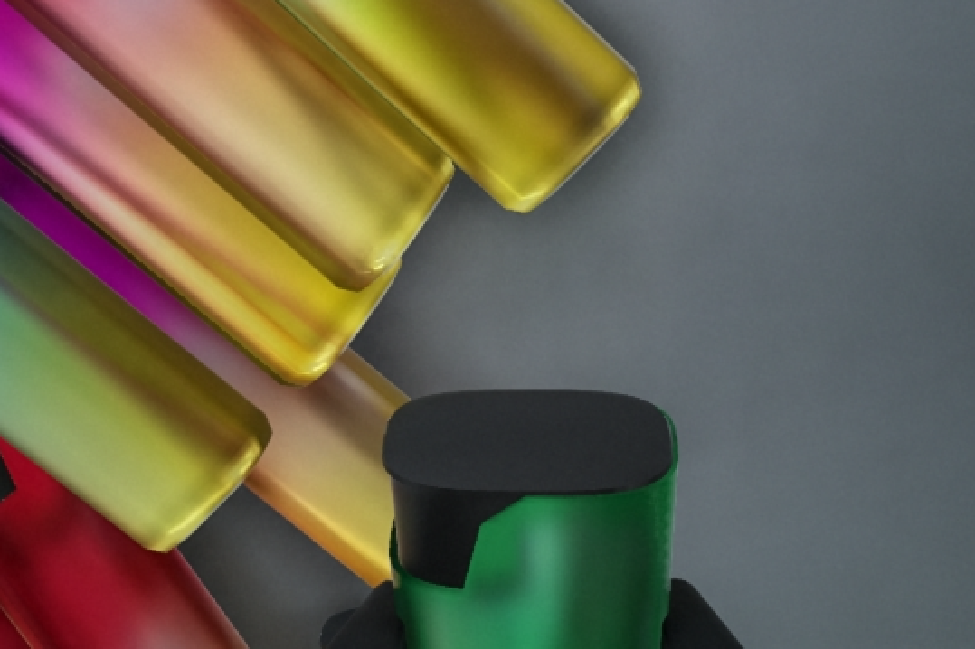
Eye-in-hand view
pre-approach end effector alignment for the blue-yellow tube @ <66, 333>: Left by 2 inches, up by 0 inches
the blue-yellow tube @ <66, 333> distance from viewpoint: 6 inches
